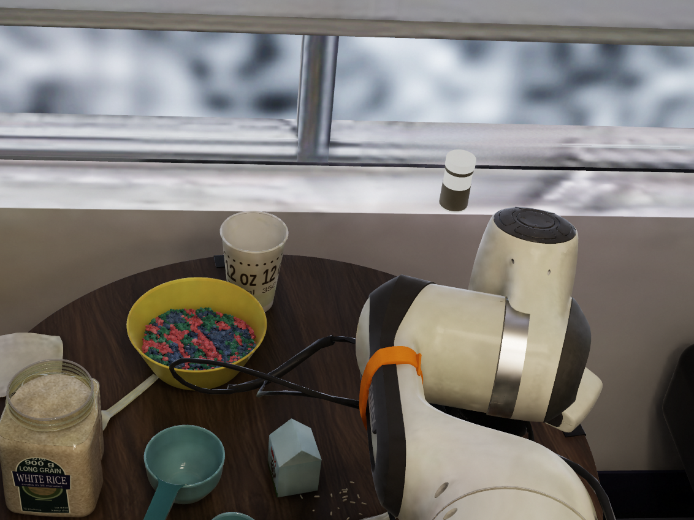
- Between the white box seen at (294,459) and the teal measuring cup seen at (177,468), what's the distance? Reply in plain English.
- Straight line: 0.5 ft.
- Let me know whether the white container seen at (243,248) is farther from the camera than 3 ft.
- Yep.
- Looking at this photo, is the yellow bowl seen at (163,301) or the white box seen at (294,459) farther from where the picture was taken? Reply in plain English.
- The yellow bowl is the farther one.
